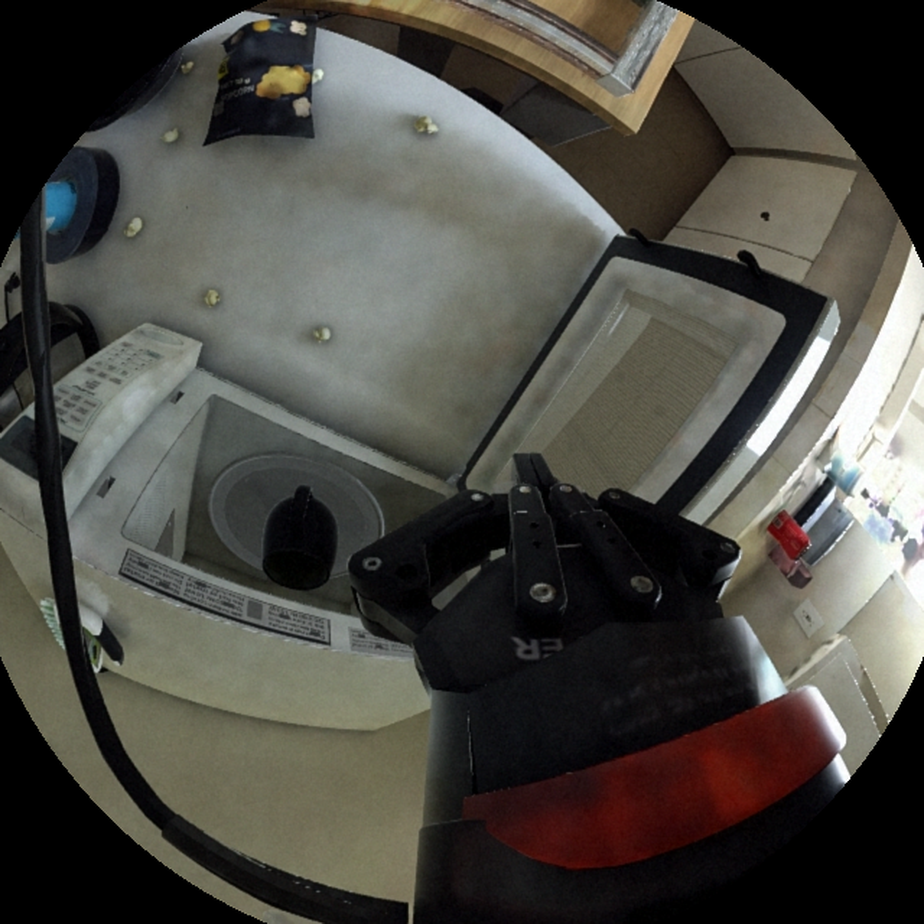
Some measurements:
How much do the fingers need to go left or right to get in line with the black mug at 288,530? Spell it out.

twenty-four centimetres left

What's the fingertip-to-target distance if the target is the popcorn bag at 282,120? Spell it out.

thirty-nine centimetres

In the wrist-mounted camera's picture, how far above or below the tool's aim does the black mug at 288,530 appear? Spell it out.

fifteen centimetres down

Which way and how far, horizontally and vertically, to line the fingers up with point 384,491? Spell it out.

fourteen centimetres left, then fifteen centimetres down

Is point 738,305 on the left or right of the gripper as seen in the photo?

right

